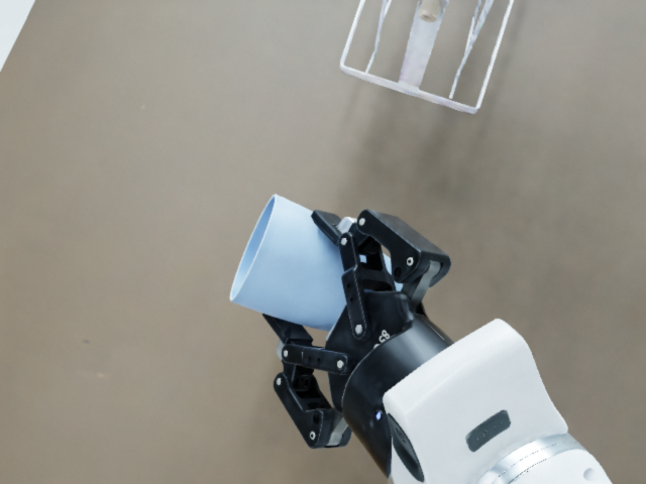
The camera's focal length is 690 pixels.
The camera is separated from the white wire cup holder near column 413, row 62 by 552 millimeters.
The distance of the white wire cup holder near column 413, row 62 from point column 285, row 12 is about 213 millimeters.
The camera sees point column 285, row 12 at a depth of 708 millimeters.
